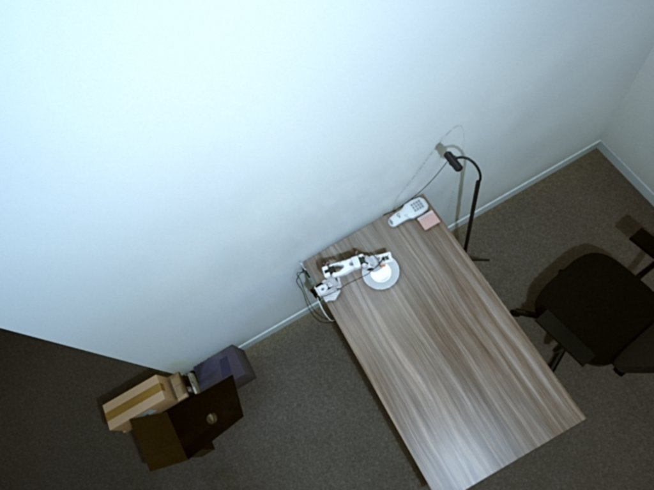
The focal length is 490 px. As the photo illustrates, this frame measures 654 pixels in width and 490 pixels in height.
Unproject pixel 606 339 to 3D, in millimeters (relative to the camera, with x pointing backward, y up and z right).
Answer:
(-2283, -436, 1292)

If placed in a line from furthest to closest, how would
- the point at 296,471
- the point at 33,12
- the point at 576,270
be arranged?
the point at 296,471, the point at 576,270, the point at 33,12

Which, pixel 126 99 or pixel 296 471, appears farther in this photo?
pixel 296 471

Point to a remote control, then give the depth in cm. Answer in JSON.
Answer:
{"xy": [418, 207], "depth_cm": 239.5}

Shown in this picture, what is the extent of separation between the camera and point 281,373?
299.6cm

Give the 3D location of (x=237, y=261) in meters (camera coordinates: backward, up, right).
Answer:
(-2.136, -0.070, -0.386)

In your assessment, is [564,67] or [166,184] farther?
[564,67]

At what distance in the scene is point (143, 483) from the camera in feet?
9.55

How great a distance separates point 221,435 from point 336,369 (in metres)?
0.79

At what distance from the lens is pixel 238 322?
2.71m

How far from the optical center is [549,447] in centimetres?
258.6

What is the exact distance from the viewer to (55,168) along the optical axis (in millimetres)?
1271

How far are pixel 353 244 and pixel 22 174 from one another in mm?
1488

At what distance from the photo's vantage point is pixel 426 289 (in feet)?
7.43

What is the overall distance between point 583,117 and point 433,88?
4.370 feet

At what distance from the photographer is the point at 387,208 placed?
2427 mm

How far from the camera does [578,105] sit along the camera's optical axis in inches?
98.49

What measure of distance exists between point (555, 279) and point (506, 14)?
1331 mm
